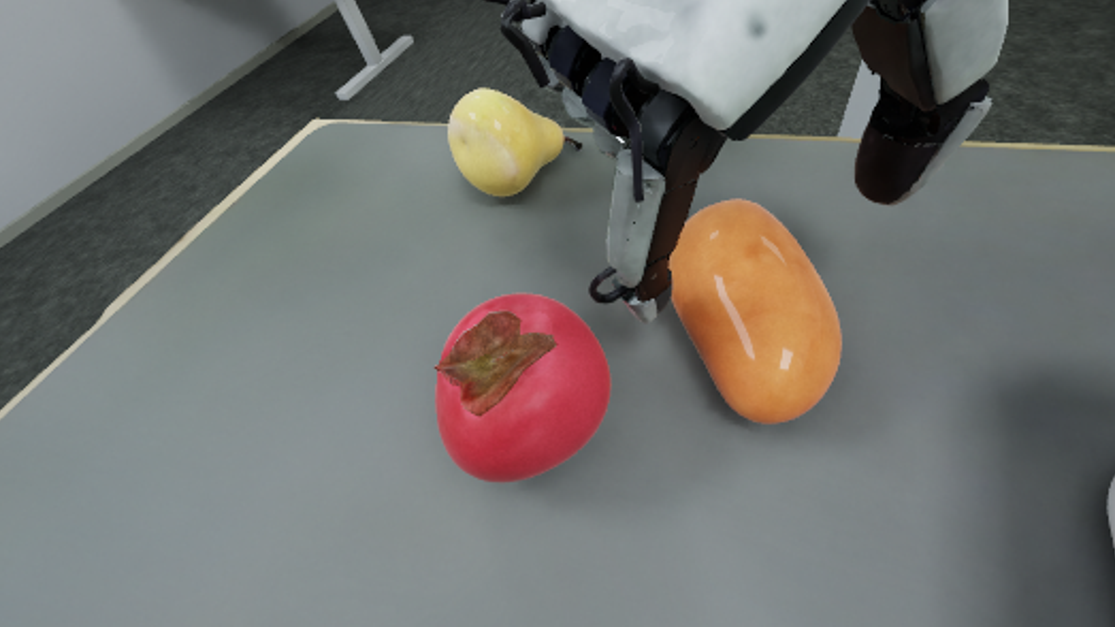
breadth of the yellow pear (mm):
68
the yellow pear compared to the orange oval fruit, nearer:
orange oval fruit
